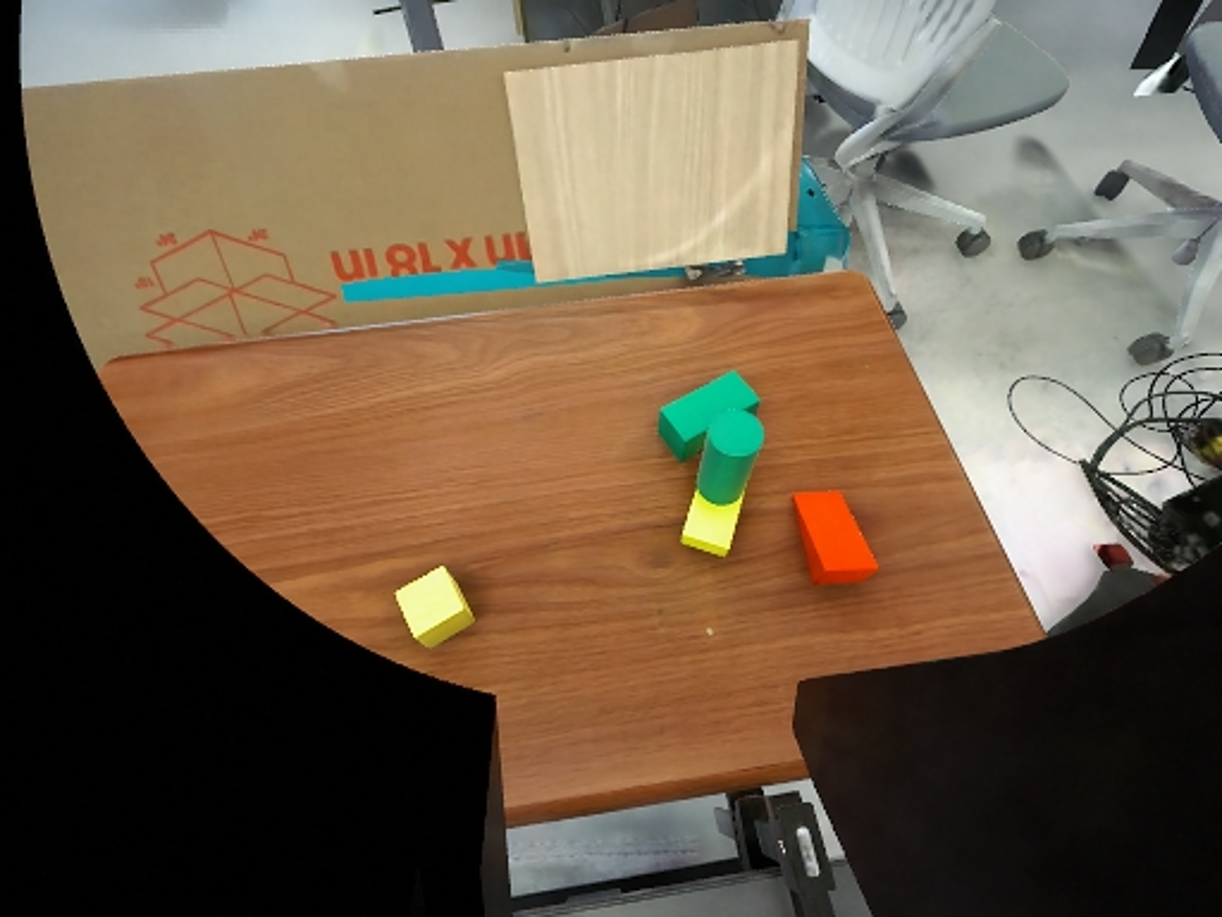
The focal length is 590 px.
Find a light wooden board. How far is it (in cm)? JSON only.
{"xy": [683, 199], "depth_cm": 48.0}
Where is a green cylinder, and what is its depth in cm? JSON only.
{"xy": [721, 450], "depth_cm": 31.0}
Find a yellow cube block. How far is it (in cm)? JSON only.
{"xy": [426, 610], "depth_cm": 31.8}
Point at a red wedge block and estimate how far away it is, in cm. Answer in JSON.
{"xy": [829, 557], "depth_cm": 33.6}
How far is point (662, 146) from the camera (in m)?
0.460
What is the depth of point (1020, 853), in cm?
5.5
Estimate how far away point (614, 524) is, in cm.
37.3
